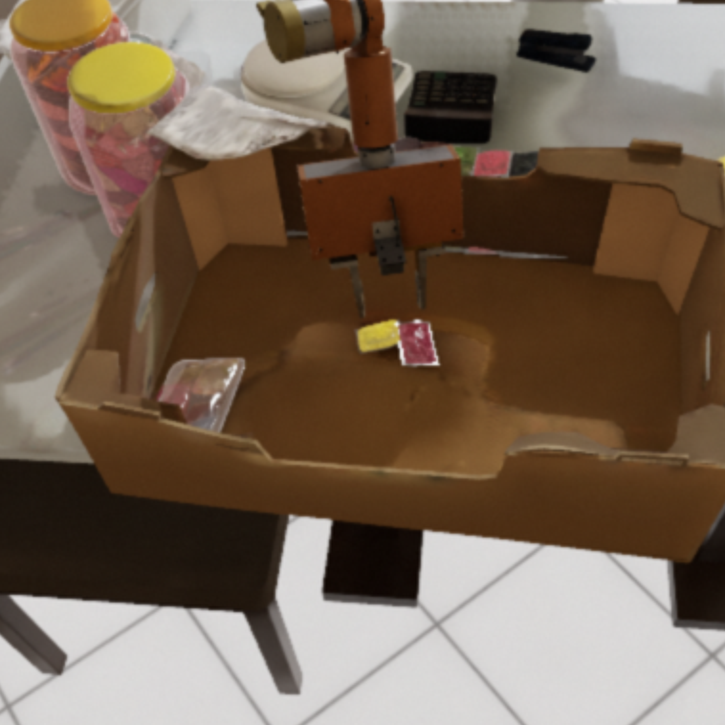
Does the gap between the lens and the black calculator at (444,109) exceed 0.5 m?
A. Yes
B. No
A
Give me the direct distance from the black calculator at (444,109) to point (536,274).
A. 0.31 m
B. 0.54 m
A
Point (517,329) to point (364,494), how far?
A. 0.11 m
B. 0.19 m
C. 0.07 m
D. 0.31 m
D
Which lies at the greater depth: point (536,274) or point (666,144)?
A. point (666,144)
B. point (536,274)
B
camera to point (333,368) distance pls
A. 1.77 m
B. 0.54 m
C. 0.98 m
C
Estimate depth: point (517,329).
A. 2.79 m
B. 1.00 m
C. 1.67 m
B
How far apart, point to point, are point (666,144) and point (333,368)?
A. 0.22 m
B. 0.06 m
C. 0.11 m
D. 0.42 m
D
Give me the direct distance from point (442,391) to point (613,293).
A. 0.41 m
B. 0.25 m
B
